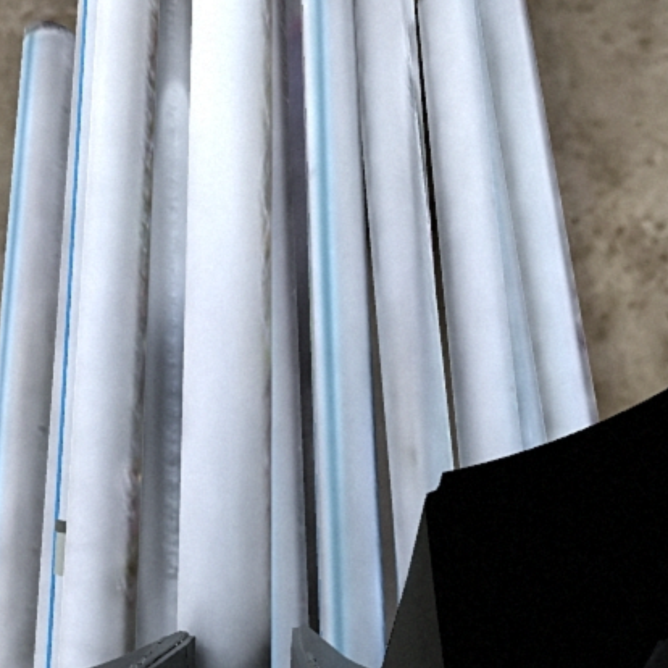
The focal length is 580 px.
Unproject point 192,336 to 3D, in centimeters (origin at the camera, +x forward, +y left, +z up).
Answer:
(10.4, 2.6, 0.0)

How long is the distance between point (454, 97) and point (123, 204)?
0.318 ft

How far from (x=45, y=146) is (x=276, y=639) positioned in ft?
0.51

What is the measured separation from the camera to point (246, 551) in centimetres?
9.9

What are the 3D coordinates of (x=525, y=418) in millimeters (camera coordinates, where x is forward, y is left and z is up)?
(168, -53, -23)

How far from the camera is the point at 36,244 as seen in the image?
16.6 centimetres

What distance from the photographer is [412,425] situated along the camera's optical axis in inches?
5.92

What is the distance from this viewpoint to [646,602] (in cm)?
2.2

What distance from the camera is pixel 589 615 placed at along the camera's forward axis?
0.074 ft

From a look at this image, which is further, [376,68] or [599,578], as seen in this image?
[376,68]

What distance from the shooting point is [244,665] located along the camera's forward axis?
0.10 meters

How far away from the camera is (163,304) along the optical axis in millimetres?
154

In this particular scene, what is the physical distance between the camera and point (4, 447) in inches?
6.19

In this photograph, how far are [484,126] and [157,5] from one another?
0.10 meters

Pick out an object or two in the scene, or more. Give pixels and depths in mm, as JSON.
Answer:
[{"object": "white pipe", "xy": [242, 350], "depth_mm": 102}, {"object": "stacked pipe", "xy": [349, 292], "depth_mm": 154}]

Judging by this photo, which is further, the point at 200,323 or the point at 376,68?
the point at 376,68

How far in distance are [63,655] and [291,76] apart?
167 millimetres

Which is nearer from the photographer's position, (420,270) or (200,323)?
(200,323)
